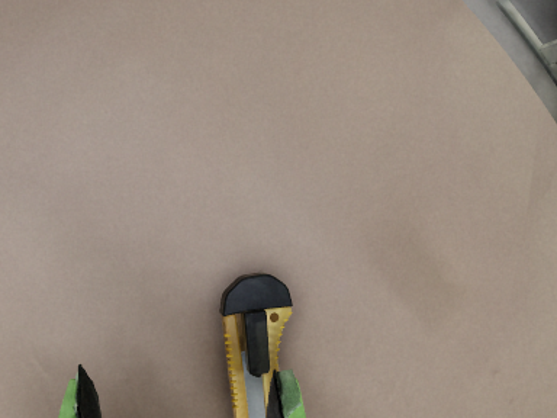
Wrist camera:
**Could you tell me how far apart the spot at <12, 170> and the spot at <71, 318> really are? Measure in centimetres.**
8.1

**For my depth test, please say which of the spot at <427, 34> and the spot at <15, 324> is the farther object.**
spot at <427, 34>

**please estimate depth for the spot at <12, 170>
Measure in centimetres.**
19.8

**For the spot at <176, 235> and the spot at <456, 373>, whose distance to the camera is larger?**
spot at <456, 373>

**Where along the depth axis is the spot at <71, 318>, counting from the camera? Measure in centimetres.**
20.4

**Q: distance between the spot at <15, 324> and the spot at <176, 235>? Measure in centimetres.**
9.5

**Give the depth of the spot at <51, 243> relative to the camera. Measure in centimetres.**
20.3

